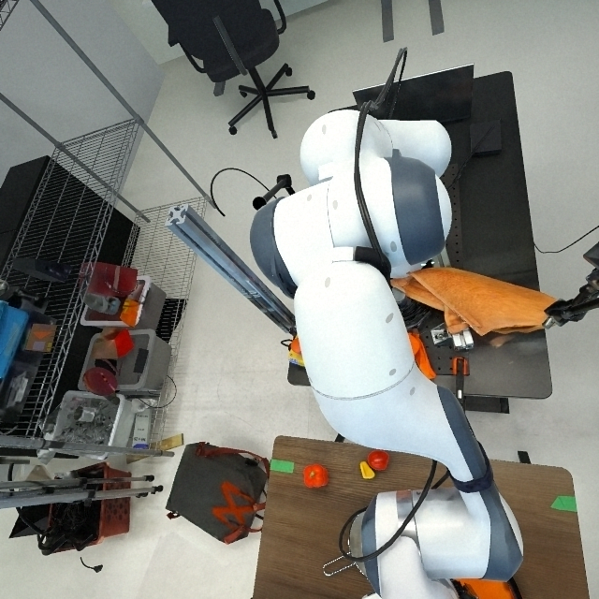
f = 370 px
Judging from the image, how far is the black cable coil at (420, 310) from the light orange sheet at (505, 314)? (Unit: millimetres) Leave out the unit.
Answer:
182
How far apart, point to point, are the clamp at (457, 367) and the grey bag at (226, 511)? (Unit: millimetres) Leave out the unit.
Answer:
1153
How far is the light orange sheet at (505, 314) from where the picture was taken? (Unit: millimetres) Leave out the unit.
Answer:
795
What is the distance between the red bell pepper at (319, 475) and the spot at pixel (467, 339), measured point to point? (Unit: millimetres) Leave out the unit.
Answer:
443
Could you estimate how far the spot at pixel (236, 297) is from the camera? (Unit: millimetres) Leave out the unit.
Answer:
2073
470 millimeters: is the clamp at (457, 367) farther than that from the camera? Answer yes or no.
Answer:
yes
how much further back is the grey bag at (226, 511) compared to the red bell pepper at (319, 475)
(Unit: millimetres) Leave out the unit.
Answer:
667
